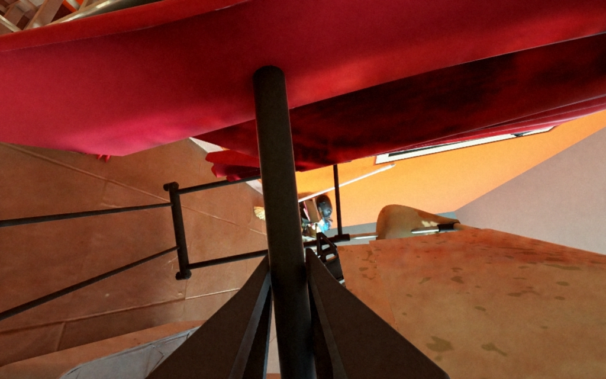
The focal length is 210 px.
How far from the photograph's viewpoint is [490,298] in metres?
0.220

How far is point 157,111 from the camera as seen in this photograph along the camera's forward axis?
0.101m

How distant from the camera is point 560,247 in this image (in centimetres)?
31.5

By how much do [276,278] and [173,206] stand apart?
88.0 centimetres

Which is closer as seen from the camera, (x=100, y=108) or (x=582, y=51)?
(x=100, y=108)

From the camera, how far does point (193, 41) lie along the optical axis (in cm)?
7.4

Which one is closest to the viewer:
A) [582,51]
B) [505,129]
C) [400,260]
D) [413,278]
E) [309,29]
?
[309,29]

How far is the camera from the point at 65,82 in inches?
3.16

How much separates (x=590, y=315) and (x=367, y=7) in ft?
0.980

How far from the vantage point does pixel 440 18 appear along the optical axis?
0.087 metres

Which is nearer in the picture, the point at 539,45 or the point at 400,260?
the point at 539,45

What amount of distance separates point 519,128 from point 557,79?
49.7 centimetres

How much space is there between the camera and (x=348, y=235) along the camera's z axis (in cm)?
68.9

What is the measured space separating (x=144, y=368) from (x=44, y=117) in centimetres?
63.2

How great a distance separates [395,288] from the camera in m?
0.276

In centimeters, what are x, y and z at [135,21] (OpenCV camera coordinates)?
(-4.9, -4.9, 6.0)

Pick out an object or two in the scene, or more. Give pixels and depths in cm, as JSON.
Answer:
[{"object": "black helmet", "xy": [323, 199], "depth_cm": 206.1}, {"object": "pole", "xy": [296, 351], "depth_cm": 8.3}]

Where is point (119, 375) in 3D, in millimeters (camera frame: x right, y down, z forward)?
(-376, 382, 421)
